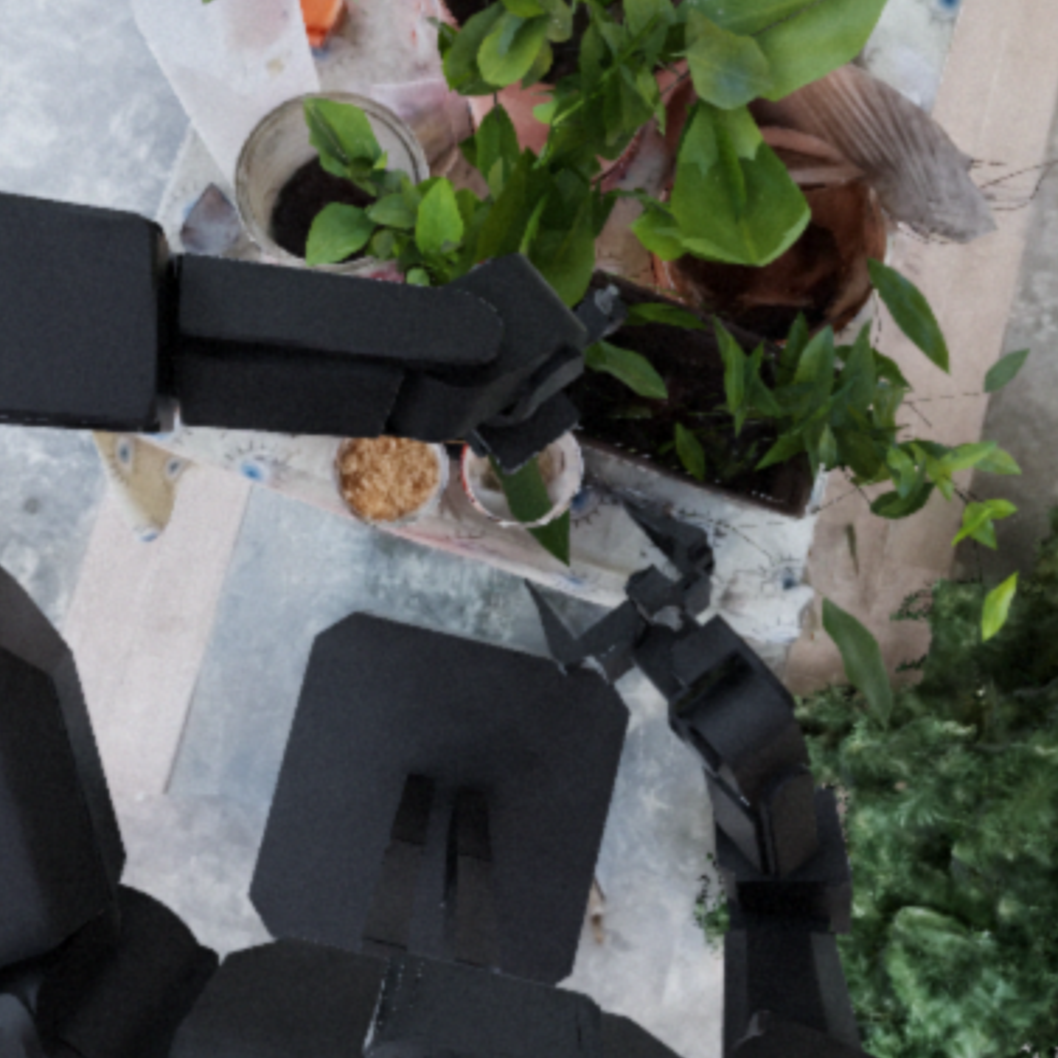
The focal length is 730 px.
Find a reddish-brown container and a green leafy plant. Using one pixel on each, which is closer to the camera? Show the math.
Reddish-brown container: pixel (851, 211), depth ≈ 75.5 cm
Green leafy plant: pixel (747, 7), depth ≈ 46.3 cm
Depths: 46.3 < 75.5
Closer: green leafy plant
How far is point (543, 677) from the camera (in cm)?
135.8
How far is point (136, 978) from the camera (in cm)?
36.5
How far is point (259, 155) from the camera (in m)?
0.673
